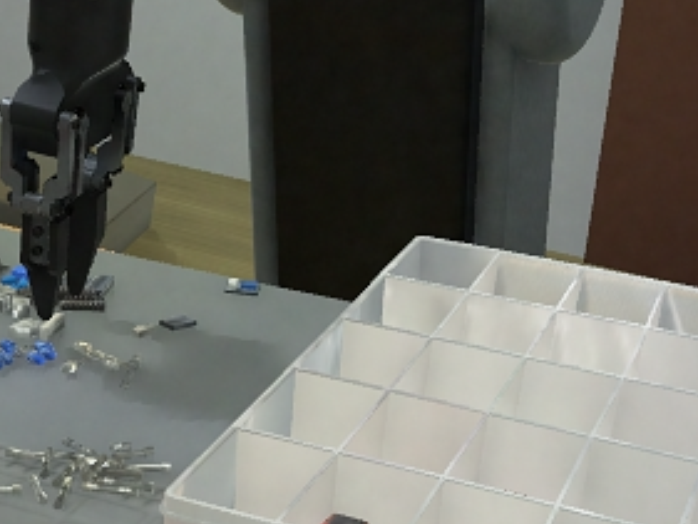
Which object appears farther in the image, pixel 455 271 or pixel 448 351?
pixel 455 271

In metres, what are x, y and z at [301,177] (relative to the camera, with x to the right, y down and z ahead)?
(-0.035, -0.063, 1.102)

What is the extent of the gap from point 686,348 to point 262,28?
461mm

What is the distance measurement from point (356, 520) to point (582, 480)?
0.099 meters

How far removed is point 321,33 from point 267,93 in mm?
80

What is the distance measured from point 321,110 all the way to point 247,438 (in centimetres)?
50.3

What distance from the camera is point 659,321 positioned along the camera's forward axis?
79.3cm

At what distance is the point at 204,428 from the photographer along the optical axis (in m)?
0.682

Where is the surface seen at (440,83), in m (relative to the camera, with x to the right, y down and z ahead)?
(0.062, -0.121, 1.015)

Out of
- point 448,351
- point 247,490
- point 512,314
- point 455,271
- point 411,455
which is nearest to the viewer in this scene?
point 247,490

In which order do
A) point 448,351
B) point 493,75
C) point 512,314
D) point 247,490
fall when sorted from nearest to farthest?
point 247,490 < point 448,351 < point 512,314 < point 493,75

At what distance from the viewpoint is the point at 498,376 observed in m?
0.694

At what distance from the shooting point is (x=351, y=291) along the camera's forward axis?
1134mm

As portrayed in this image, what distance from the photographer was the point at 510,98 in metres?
1.014

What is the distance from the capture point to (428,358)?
2.294ft

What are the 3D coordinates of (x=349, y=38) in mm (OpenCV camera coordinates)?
(0, -154, 1028)

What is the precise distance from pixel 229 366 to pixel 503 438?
173 mm

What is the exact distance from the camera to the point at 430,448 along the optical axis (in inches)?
25.33

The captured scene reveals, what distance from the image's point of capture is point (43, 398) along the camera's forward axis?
0.697 m

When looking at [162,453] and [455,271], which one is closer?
[162,453]

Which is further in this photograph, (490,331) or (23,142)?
(490,331)

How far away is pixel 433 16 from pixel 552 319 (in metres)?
0.327

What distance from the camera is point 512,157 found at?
1046mm
